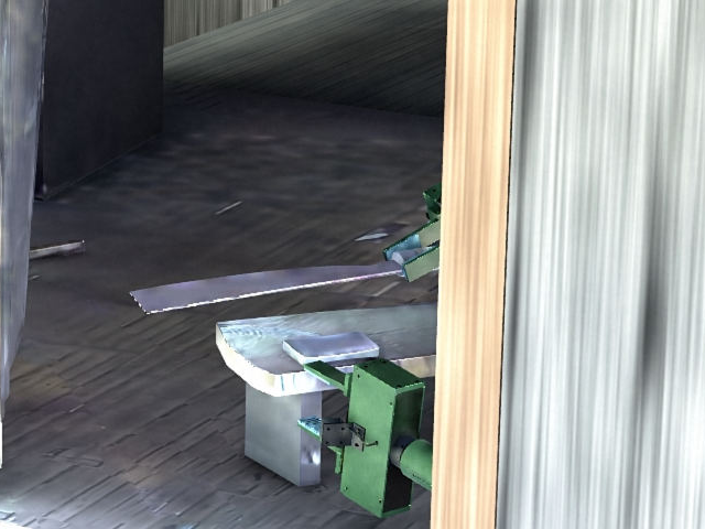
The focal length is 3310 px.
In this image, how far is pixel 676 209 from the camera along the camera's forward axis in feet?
10.32

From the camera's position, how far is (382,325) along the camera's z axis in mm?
3834

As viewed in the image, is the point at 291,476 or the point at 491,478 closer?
the point at 491,478

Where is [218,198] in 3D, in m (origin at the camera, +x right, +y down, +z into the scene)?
(-0.200, -0.098, 4.954)

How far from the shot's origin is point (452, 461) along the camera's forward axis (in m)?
3.31

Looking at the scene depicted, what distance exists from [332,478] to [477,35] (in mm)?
755

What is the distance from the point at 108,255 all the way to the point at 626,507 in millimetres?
1546

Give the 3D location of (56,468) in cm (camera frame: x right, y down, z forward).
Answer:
(-33.7, 23.3, 377.5)

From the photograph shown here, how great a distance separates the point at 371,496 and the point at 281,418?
0.22 metres

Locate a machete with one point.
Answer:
(285, 280)

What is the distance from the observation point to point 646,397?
3205mm

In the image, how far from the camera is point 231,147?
207.34 inches

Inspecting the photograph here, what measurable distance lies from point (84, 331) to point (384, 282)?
1.544ft

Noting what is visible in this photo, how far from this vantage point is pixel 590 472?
325.1cm

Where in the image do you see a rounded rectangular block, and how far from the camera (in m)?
[302,347], 3.716 m

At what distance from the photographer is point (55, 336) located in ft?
13.99

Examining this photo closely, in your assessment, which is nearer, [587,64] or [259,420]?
[587,64]

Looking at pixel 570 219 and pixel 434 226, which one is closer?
pixel 570 219

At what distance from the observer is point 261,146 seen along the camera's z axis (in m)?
5.28

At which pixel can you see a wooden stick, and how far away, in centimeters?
[36, 255], 460.2 centimeters
